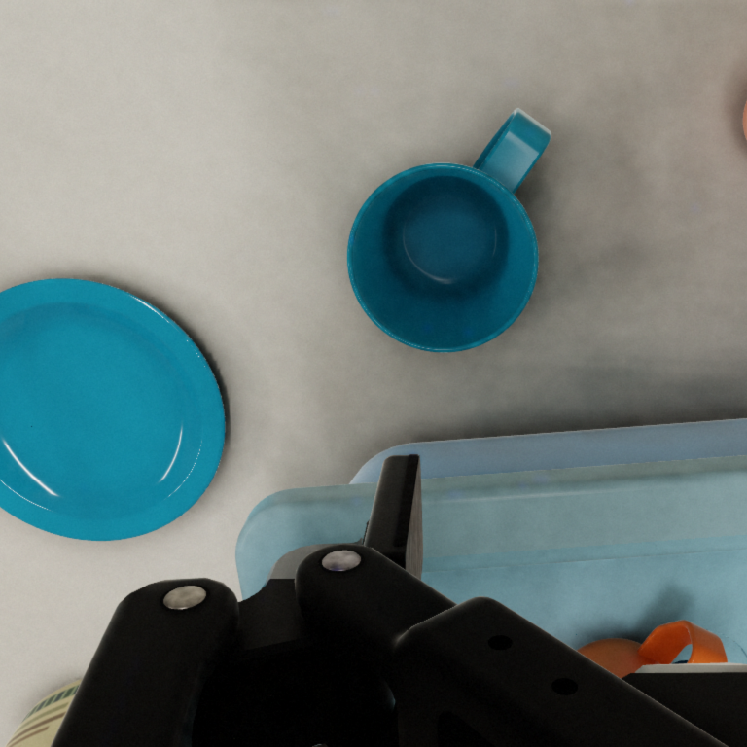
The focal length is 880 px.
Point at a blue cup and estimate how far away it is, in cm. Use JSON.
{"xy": [430, 238], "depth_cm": 29.3}
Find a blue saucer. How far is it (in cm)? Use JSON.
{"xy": [73, 409], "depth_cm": 30.9}
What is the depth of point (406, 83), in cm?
28.0
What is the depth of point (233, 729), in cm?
10.5
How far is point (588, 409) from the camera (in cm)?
31.8
